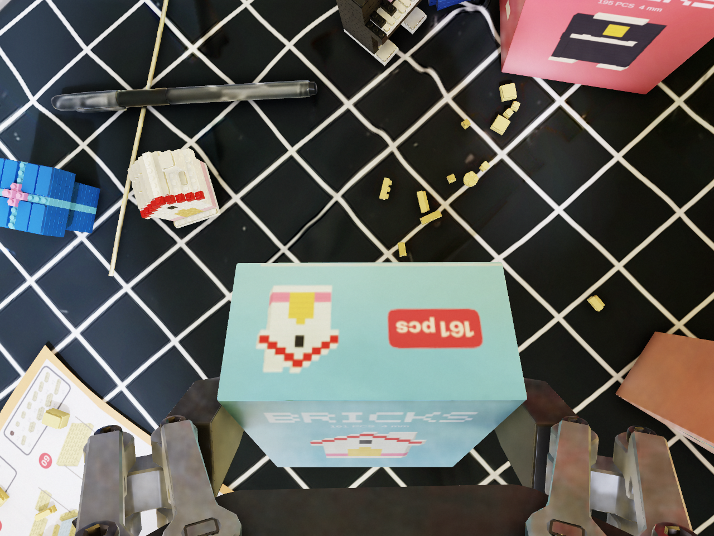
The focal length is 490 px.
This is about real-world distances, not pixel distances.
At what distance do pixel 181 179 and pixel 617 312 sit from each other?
0.241 meters

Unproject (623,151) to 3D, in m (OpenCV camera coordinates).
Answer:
(0.144, -0.063, 0.266)

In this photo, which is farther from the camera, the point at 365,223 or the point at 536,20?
the point at 365,223

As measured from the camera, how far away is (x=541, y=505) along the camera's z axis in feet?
0.277

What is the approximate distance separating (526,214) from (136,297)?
0.231 meters

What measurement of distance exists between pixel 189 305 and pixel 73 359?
80 millimetres

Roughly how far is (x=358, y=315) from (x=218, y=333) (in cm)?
17.6

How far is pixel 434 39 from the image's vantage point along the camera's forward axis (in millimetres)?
274

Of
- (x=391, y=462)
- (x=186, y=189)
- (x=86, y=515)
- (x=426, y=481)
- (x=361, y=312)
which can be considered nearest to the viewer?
(x=86, y=515)

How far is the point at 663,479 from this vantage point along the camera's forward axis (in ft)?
0.269

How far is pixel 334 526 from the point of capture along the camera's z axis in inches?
3.17

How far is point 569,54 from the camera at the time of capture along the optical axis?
23.8cm

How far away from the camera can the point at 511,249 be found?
27.2 cm

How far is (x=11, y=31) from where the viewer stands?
0.305 meters

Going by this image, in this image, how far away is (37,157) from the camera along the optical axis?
0.302m

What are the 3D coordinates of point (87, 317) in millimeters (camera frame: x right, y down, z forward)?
(-163, 30, 297)

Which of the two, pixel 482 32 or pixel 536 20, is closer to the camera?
pixel 536 20

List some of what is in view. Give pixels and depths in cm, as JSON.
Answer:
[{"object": "white toy brick model", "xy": [155, 177], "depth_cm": 24.7}, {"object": "light blue product box", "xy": [400, 383], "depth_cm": 12.5}, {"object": "pen", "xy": [78, 105], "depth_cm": 28.6}, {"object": "wooden skewer", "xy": [115, 250], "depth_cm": 29.3}]
